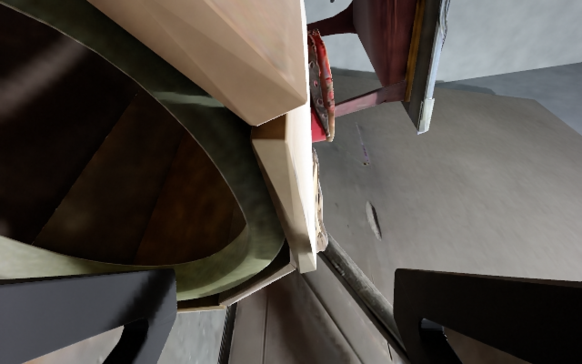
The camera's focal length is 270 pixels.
Of the surface at (416,248) and the surface at (365,347), the more distant from the viewpoint is the surface at (416,248).
From the viewpoint, the surface at (246,302) is farther than the surface at (40,252) by approximately 52.9cm.
Looking through the camera, the surface at (219,318) is about 60.1cm away.
Looking through the camera, the surface at (38,55) is about 16.3cm away.
Measured in 3D, the distance from the surface at (416,248) to the surface at (38,55) is 90.2cm.
The straight-line distance between the surface at (219,318) and the surface at (311,26) is 140.7cm.
Measured from the camera, the surface at (311,26) is 140.3cm away.
